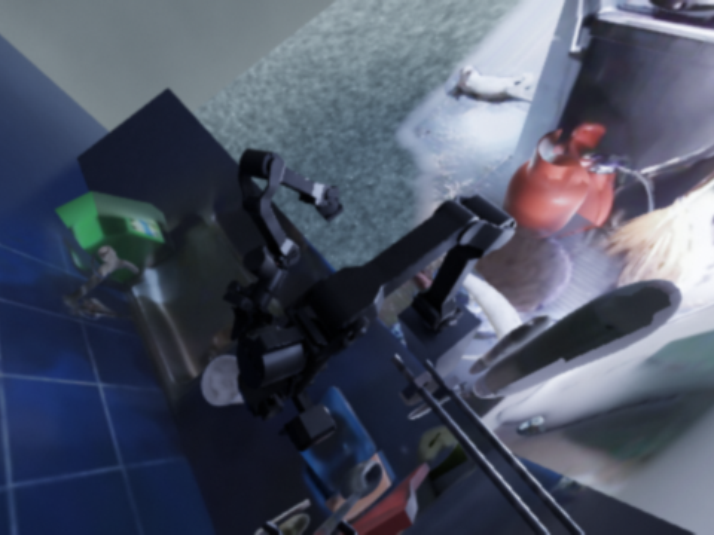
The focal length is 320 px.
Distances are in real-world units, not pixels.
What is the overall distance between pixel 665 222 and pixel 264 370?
1.494 metres

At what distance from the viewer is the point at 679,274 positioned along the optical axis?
1.357 metres

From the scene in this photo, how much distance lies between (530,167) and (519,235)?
0.405 meters

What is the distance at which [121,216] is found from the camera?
0.974m

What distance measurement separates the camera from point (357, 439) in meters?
0.699

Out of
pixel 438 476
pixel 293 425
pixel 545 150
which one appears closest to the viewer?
pixel 293 425

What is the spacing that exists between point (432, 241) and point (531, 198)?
1270mm

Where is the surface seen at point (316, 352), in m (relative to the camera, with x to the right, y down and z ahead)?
(-0.048, 0.096, 0.353)

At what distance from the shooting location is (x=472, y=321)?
2.597 feet

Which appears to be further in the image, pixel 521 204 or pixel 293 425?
pixel 521 204

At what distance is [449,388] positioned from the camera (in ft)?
0.838

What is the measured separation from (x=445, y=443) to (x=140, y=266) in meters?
1.096

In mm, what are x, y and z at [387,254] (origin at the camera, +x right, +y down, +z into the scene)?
(34, -15, 391)

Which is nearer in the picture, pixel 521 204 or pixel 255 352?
pixel 255 352

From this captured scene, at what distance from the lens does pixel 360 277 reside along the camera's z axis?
0.377 metres

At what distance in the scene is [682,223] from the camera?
1.193m

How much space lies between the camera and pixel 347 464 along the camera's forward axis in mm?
683
